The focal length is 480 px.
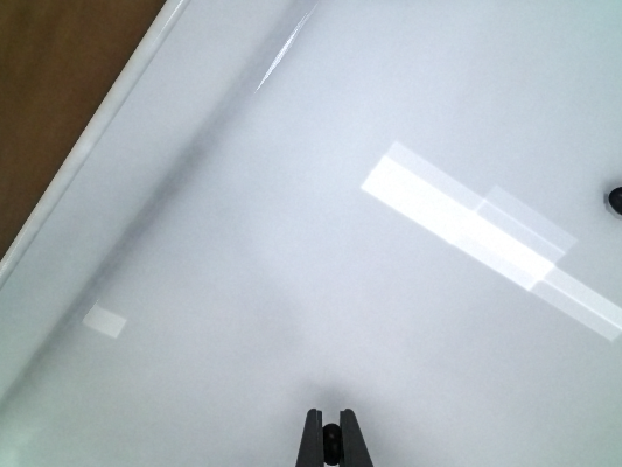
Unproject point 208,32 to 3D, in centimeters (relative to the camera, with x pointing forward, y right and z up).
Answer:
(7.0, -1.5, 2.9)

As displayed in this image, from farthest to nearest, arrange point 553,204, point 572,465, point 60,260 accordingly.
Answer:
1. point 572,465
2. point 553,204
3. point 60,260

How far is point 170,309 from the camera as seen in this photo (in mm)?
119

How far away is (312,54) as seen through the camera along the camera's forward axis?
0.094 m

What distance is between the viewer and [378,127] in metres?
0.100

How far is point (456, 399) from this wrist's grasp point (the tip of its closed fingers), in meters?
0.045

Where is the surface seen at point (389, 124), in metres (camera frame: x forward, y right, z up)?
(0.100, 0.016, 0.023)

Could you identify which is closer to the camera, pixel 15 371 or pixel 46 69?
pixel 46 69

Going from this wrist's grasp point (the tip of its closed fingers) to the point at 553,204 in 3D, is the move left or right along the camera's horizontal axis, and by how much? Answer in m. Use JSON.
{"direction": "right", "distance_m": 0.050}

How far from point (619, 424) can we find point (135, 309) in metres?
0.139

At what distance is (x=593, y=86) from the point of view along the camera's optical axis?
0.322 ft

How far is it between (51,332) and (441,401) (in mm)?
104

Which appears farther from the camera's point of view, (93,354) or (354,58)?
(93,354)

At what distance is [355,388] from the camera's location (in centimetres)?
13.2

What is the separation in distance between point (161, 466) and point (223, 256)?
0.076 metres

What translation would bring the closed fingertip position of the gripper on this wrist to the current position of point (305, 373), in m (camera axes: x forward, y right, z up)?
(0.021, -0.006, 0.006)

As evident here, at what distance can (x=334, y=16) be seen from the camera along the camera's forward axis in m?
0.091

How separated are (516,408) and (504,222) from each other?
60 millimetres

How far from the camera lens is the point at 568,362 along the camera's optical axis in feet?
0.428

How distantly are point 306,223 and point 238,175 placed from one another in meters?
0.019

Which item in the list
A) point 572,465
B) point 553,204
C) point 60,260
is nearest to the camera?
point 60,260

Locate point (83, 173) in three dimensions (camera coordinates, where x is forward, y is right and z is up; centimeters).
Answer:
(7.2, -3.4, 0.9)

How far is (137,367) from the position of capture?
0.127m

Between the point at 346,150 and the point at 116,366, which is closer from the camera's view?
the point at 346,150

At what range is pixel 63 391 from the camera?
13.0 centimetres

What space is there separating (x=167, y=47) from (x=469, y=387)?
4.52 inches

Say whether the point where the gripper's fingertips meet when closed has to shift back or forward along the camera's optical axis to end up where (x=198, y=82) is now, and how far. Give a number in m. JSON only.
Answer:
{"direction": "back", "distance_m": 0.029}
